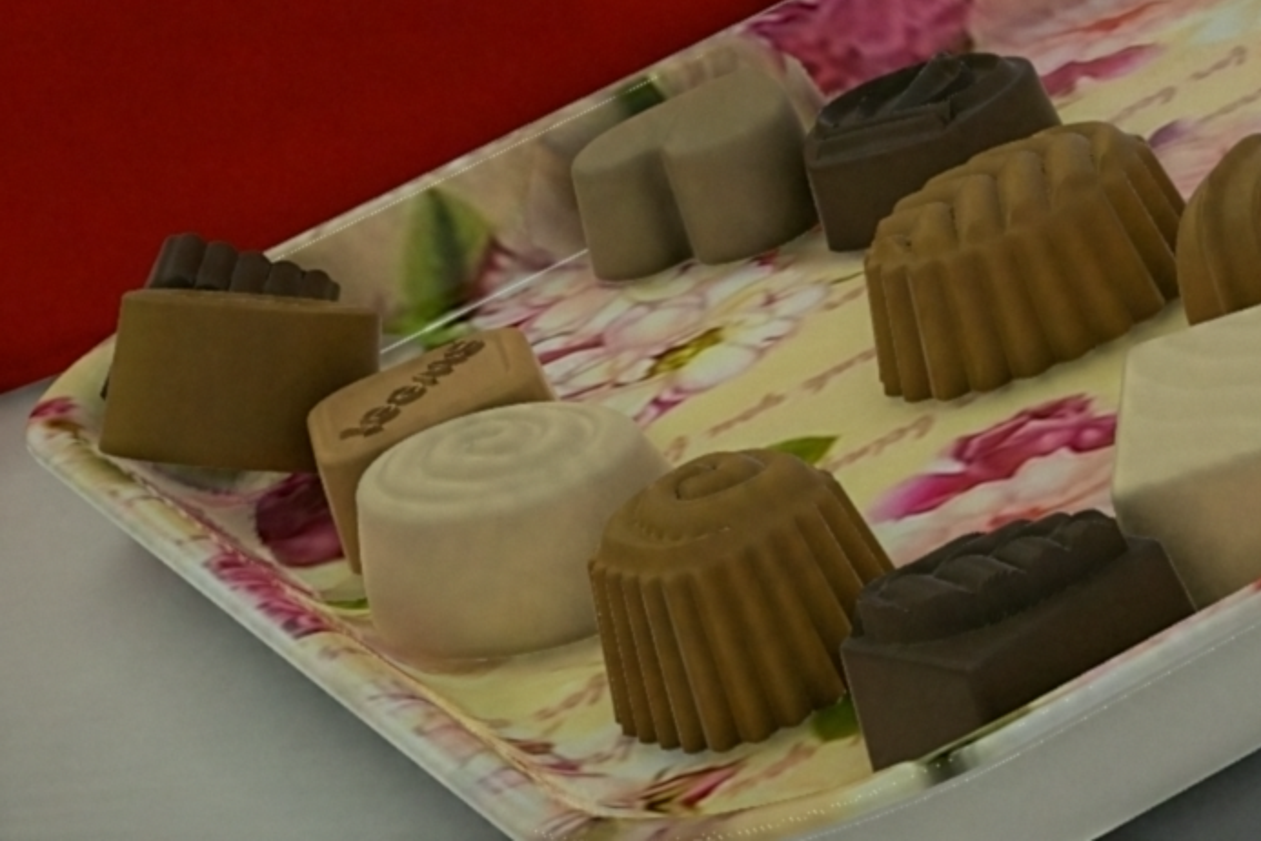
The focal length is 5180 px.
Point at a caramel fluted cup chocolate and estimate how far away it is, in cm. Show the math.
Position in the image: (681, 585)
Edge pixels: (719, 451), (772, 735)
Apparent span = √((772 − 719)² + (735 − 451)²) = 289 px
Real span ≈ 2.5 cm
Depth = focal length × real span ÷ apparent span = 5180 × 2.5 ÷ 289 = 44.8 cm
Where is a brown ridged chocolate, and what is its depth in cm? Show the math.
Position in the image: (1045, 246)
Edge pixels: (871, 321), (1180, 193)
Apparent span = √((1180 − 871)² + (321 − 193)²) = 334 px
Real span ≈ 3.3 cm
Depth = focal length × real span ÷ apparent span = 5180 × 3.3 ÷ 334 = 51.2 cm
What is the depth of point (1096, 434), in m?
0.470
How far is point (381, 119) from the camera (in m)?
0.619
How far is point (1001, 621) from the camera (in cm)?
40.2
